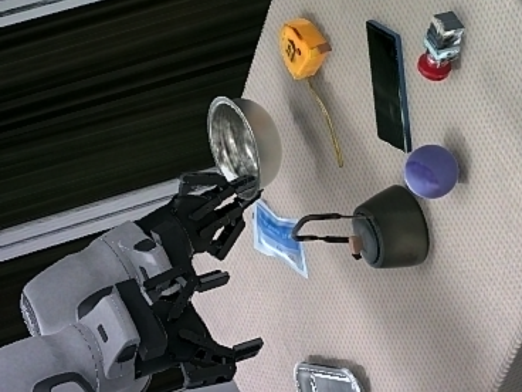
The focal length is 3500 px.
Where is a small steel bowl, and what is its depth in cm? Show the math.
Location: (246, 129)
Edge pixels: (231, 99), (261, 188)
Span in pixels = sqrt((261 - 231)**2 + (188 - 99)**2) = 94 px
Actual span ~ 12.0 cm
Distance from the camera = focal length * actual span / span in pixels = 3500 * 12.0 / 94 = 446.8 cm
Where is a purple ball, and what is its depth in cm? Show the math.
Location: (434, 175)
Edge pixels: (404, 171), (458, 171)
Span in pixels = 458 - 404 = 54 px
Actual span ~ 6.3 cm
Distance from the camera = focal length * actual span / span in pixels = 3500 * 6.3 / 54 = 408.3 cm
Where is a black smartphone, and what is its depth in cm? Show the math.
Location: (395, 94)
Edge pixels: (382, 24), (395, 147)
Span in pixels = sqrt((395 - 382)**2 + (147 - 24)**2) = 124 px
Actual span ~ 15.8 cm
Distance from the camera = focal length * actual span / span in pixels = 3500 * 15.8 / 124 = 446.0 cm
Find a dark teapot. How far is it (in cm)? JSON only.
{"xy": [406, 226], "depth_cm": 425.8}
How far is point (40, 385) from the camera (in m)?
3.867
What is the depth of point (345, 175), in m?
4.447
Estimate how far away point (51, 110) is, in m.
4.829
